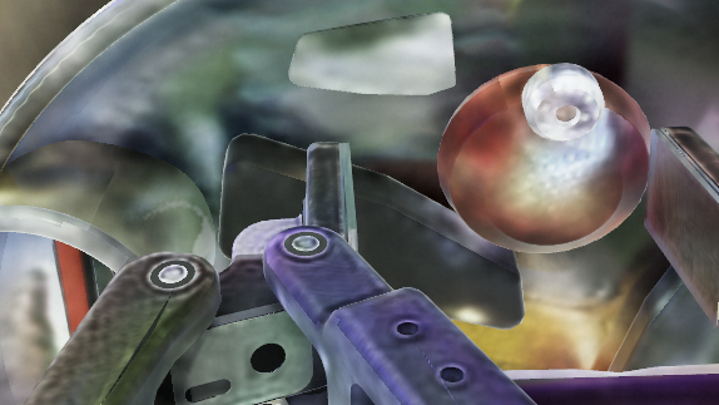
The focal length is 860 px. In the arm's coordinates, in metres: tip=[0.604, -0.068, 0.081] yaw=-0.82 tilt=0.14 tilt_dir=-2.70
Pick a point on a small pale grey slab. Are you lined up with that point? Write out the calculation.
Small pale grey slab: at (427, 67)
Spot straight below the gripper: (487, 153)
Gap right in the image: about -0.011 m
Gap up in the image: about 0.010 m
Image right, in the arm's axes = (cos(yaw), sin(yaw)) = (cos(-0.82), sin(-0.82)) = (0.682, -0.731)
Image up, in the arm's axes = (-sin(yaw), cos(yaw)) = (0.731, 0.682)
Move = gap right * image right + gap up * image up = -0.011 * (0.682, -0.731) + 0.010 * (0.731, 0.682) = (0.000, 0.015) m
New position = tip + move = (0.604, -0.068) + (0.000, 0.015) = (0.604, -0.053) m
Distance to move = sqrt(0.000^2 + 0.015^2) = 0.015 m
Lined up (within 0.02 m)? 0.015 < 0.02, so yes
